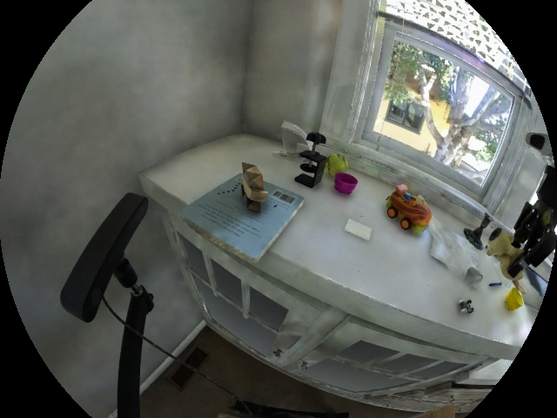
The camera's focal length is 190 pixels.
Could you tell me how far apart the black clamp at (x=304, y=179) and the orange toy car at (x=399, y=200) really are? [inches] 9.1
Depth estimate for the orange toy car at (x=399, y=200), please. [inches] 14.8
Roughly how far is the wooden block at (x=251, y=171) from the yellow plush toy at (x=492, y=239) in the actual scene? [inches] 16.3
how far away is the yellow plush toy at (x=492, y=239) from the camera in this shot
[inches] 6.5
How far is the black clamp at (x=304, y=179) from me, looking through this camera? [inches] 18.1
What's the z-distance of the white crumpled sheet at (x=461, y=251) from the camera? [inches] 11.5
